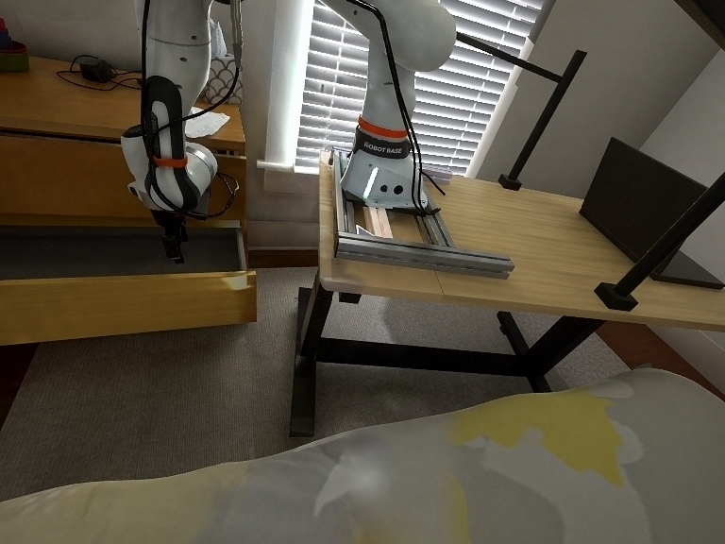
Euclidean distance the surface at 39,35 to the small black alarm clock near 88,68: 0.238 meters.
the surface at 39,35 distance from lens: 1.017 meters.
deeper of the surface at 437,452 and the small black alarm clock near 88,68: The small black alarm clock near 88,68.
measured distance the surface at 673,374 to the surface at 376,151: 0.828 meters.
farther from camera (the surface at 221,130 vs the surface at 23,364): The surface at 23,364.
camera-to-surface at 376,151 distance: 0.742 meters.
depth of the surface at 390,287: 0.647 meters.
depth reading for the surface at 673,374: 0.764 meters.
